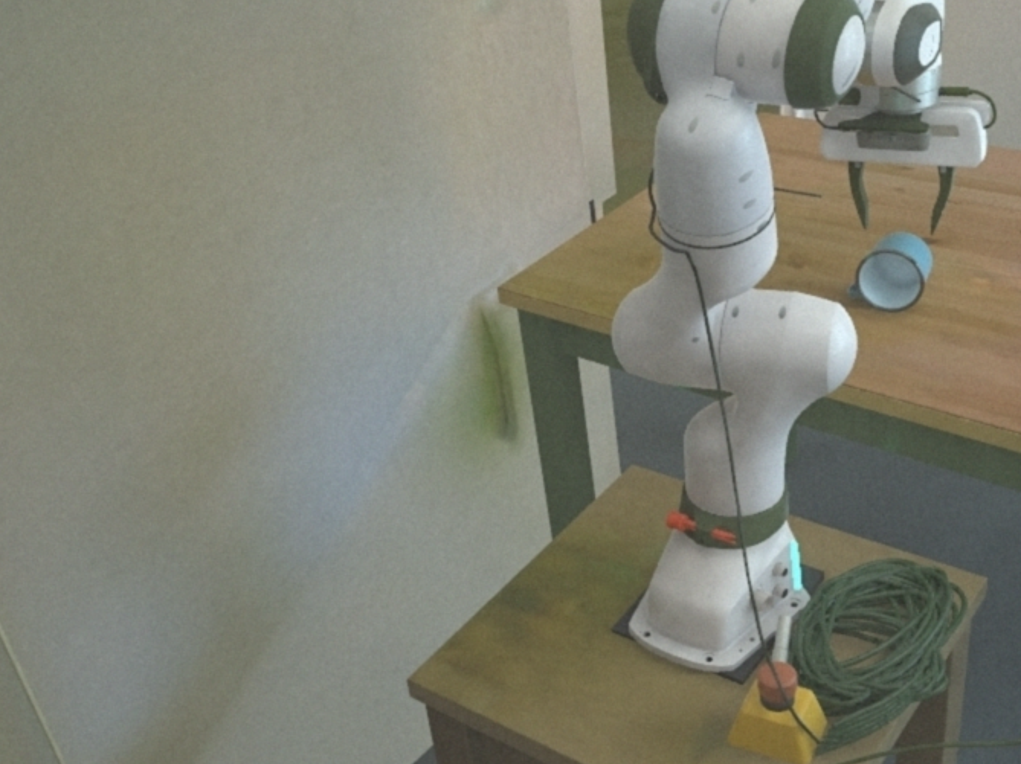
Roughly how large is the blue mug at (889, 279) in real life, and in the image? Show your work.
Actual size ≈ 10.9 cm
Edges: (877, 309), (909, 233)
Size in the image = sqrt((909 - 877)^2 + (309 - 233)^2) = 82 px
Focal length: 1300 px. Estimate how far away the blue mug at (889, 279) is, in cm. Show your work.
Distance = focal length * actual size / size in the image = 1300 * 10.9 / 82 = 172.8 cm
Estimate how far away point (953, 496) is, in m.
2.556
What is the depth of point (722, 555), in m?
1.439
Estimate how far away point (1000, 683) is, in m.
2.142
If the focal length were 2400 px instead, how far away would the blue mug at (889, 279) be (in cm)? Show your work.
Distance = focal length * actual size / size in the image = 2400 * 10.9 / 82 = 319.0 cm
